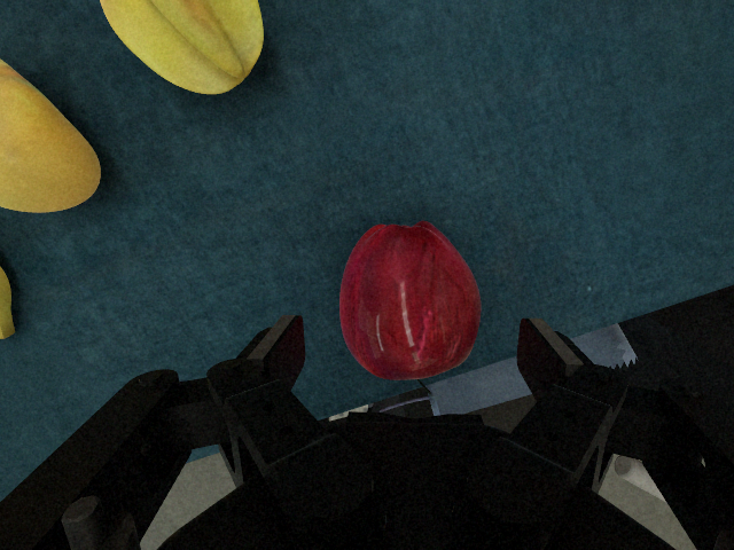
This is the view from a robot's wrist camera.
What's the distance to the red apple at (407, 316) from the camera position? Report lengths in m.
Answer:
0.17 m
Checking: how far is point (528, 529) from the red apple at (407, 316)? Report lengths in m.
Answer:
0.12 m
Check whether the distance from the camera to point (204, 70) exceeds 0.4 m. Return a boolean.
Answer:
false
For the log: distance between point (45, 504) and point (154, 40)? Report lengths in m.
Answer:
0.19 m
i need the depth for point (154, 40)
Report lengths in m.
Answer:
0.18 m
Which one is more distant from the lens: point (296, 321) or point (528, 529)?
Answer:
point (296, 321)
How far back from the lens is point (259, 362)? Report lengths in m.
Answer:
0.11 m
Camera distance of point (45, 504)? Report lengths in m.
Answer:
0.06 m
